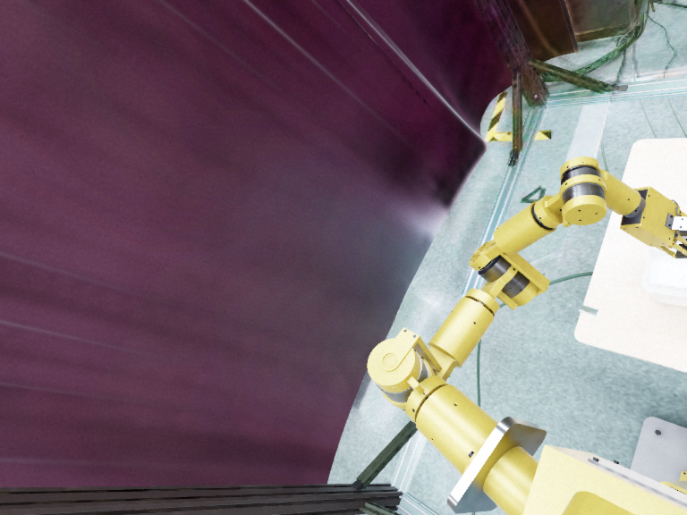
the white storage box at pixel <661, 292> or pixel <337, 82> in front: white storage box at pixel <661, 292>
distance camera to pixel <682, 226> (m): 0.80
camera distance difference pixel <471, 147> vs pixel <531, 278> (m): 1.34
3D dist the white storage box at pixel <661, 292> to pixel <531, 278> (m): 0.30
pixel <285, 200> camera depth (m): 1.76
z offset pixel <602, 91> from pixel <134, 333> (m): 0.48
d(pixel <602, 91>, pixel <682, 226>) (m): 1.47
